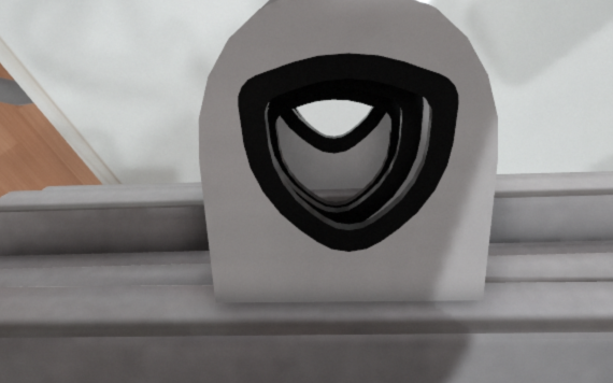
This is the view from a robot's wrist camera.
depth from camera for the point at (317, 67)
(in m) Digits only.
0.037
If you stretched a string from the point at (566, 190) straight to the point at (328, 33), how long would it be in m? Digits only.
0.041
Can you tell how far the point at (128, 247) is from the camera in m? Digits only.
0.066
How far away from the viewer does the point at (566, 190) sit in m? Digits only.
0.062
